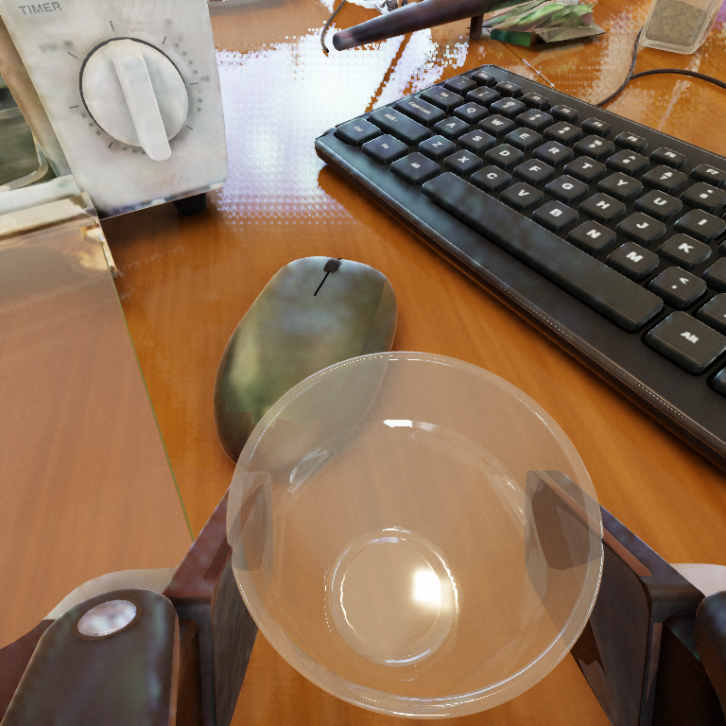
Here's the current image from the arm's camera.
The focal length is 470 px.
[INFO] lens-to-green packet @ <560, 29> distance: 38 cm
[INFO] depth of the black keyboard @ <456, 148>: 25 cm
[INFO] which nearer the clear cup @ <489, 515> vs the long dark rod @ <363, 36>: The clear cup
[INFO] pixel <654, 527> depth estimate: 14 cm
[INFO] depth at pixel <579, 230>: 20 cm
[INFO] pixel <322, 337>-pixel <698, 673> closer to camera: Pixel <698, 673>
